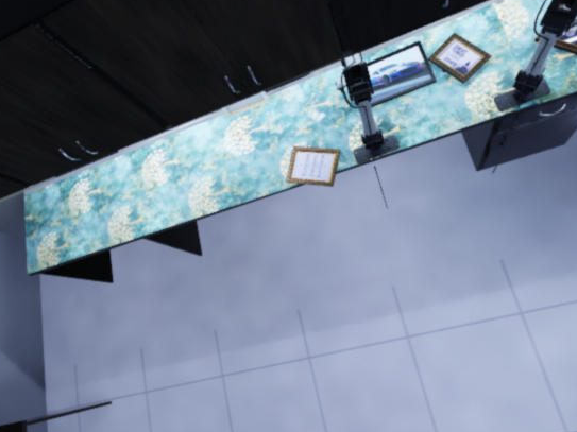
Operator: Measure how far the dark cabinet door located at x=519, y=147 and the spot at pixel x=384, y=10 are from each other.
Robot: 1.33m
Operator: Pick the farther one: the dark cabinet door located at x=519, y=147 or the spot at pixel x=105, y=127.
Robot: the dark cabinet door located at x=519, y=147
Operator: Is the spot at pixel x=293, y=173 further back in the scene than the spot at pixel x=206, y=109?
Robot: yes
